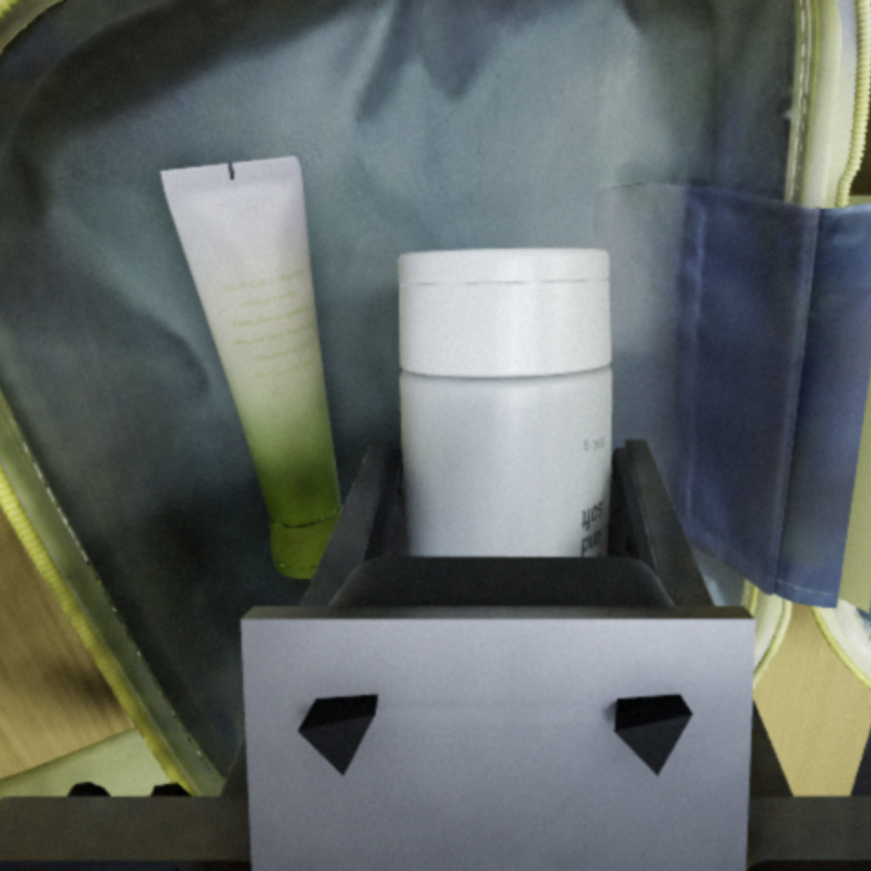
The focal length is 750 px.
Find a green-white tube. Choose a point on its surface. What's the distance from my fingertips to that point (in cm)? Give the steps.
Where the fingertips would meet: pixel (509, 498), depth ≈ 14.3 cm
Green-white tube: pixel (249, 211), depth ≈ 19.9 cm
Forward = object depth - fingertip depth = 19.9 - 14.3 = 5.6 cm
Right of the fingertips ≈ -7.0 cm
Down from the fingertips ≈ -7.2 cm
Straight-line distance = √(forward² + right² + down²) = √(5.6² + (-7.0)² + (-7.2)²) = 11.5 cm
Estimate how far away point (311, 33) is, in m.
0.191
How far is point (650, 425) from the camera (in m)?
0.306
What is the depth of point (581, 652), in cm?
3.9
